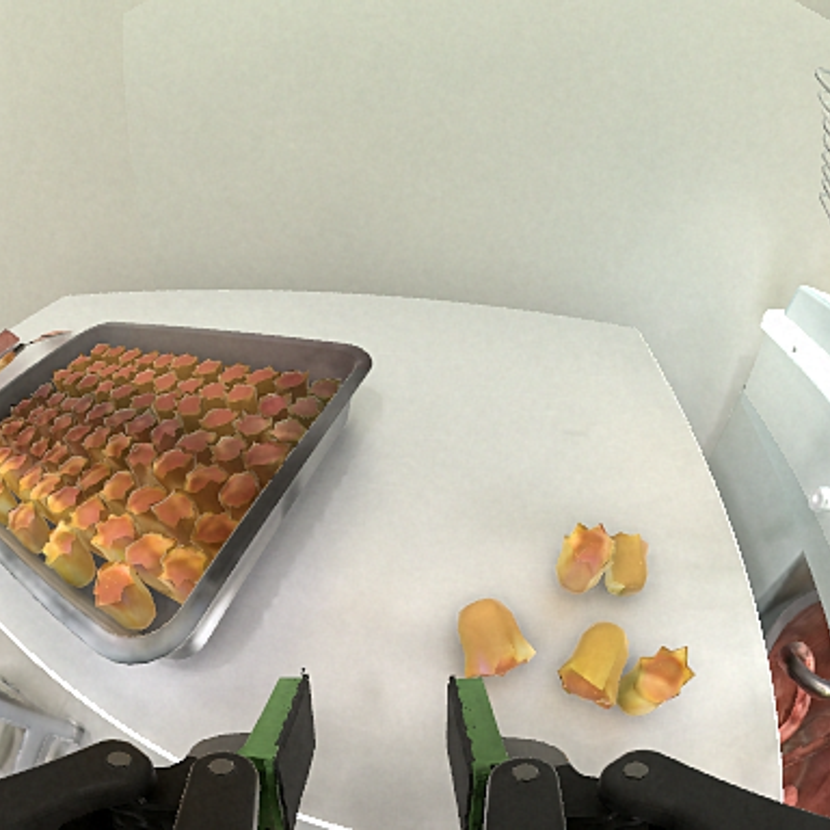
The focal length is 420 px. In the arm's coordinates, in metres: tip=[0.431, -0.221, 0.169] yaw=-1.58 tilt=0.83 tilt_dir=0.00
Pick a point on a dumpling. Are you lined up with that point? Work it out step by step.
Dumpling: pixel (483, 625)
Spot straight below the gripper: (389, 752)
Error right in the image ≈ 0.045 m
Error up in the image ≈ 0.058 m
Image right, in the arm's axes = (cos(yaw), sin(yaw)) = (cos(-1.58), sin(-1.58)) = (-0.009, -1.000)
Image up, in the arm's axes = (-sin(yaw), cos(yaw)) = (1.000, -0.009)
Move = error right × image right + error up × image up = 0.045 × (-0.009, -1.000) + 0.058 × (1.000, -0.009) = (0.058, -0.046) m
Goal = tip + move = (0.431, -0.221) + (0.058, -0.046) = (0.489, -0.267) m
Length of the move = √(0.058² + (-0.046)²) = 0.074 m
Lined up (within 0.02 m)? 0.074 ≥ 0.02, so no
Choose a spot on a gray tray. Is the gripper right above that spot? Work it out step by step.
Gray tray: pixel (184, 623)
Spot straight below the gripper: (389, 752)
Error right in the image ≈ -0.086 m
Error up in the image ≈ 0.037 m
Image right, in the arm's axes = (cos(yaw), sin(yaw)) = (cos(-1.58), sin(-1.58)) = (-0.009, -1.000)
Image up, in the arm's axes = (-sin(yaw), cos(yaw)) = (1.000, -0.009)
Move = error right × image right + error up × image up = -0.086 × (-0.009, -1.000) + 0.037 × (1.000, -0.009) = (0.038, 0.086) m
Goal = tip + move = (0.431, -0.221) + (0.038, 0.086) = (0.469, -0.135) m
Length of the move = √(0.038² + 0.086²) = 0.094 m
Lined up (within 0.02 m)? 0.094 ≥ 0.02, so no
